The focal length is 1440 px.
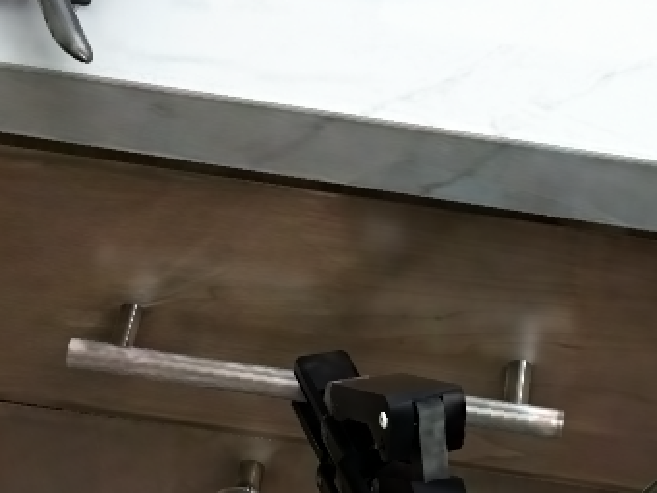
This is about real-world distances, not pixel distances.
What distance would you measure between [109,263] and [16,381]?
0.401ft

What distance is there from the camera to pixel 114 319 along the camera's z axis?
23.29 inches

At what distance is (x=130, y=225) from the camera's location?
53.3cm

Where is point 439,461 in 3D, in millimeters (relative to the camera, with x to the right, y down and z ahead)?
(36, 70, 465)

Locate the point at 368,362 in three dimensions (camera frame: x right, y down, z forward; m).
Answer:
(0.016, 0.047, 0.585)

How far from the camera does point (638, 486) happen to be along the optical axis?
0.635 meters

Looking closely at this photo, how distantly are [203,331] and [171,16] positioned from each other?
0.160 m

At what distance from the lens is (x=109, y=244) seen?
21.49 inches

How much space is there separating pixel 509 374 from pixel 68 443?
24.6 cm

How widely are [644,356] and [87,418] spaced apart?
10.60 inches

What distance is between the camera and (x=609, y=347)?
545 mm

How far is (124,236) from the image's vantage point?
54.0cm

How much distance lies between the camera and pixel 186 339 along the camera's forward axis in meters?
0.595

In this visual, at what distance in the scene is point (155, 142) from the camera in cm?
47.8

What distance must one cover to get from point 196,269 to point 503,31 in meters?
0.156

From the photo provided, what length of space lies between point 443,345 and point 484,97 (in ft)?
0.460

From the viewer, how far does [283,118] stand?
0.456 metres

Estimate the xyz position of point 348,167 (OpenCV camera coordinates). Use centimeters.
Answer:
(0.7, -2.6, 47.1)
